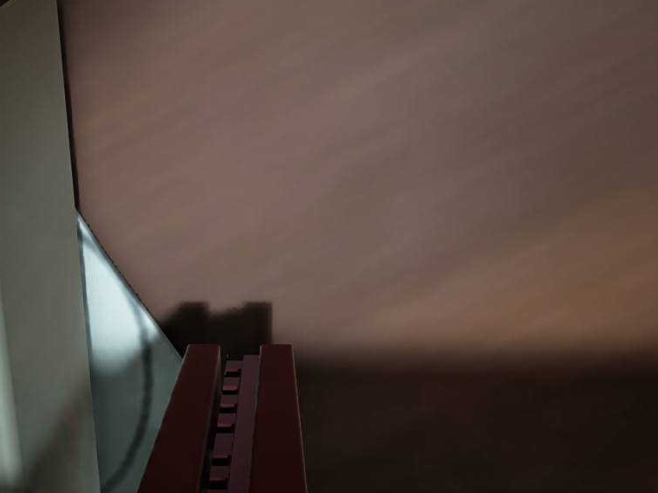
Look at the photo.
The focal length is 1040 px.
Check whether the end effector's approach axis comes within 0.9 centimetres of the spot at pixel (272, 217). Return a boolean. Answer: false
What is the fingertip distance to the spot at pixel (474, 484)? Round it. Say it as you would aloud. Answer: five centimetres
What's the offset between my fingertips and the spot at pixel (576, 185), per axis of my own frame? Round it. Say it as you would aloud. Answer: four centimetres to the right, two centimetres up, two centimetres forward
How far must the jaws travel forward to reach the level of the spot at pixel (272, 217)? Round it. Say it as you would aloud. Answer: two centimetres
